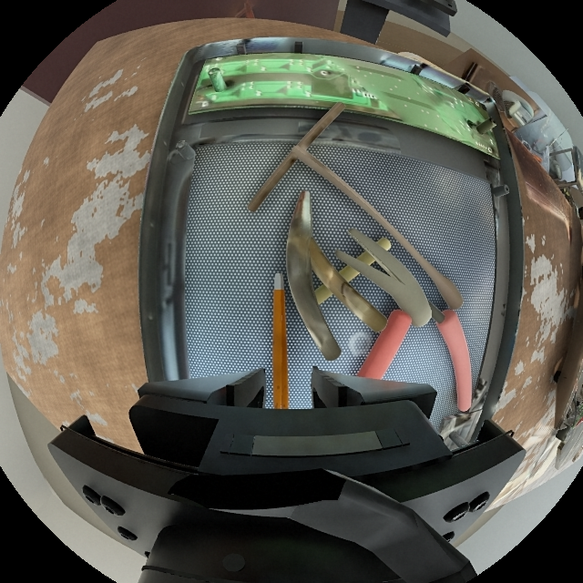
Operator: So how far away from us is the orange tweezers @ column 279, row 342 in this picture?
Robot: 0.129 metres
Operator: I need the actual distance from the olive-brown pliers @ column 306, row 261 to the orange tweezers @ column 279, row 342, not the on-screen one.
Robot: 0.047 metres
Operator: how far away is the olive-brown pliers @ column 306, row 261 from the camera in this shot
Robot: 0.118 metres
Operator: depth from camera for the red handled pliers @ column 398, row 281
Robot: 0.119 metres
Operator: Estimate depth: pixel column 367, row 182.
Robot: 0.129 metres
